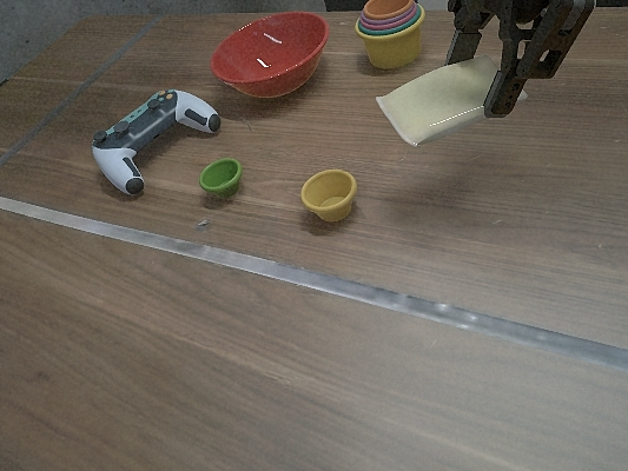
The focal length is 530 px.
the green stacking cup @ (226, 185) → the teal stacking cup @ (417, 17) length ... 0.31 m
the small yellow stacking cup @ (329, 193) depth ... 0.55 m
depth of the green stacking cup @ (226, 185) ... 0.58 m
measured distance the red bowl @ (282, 44) to the small yellow stacking cup @ (329, 193) ... 0.32 m
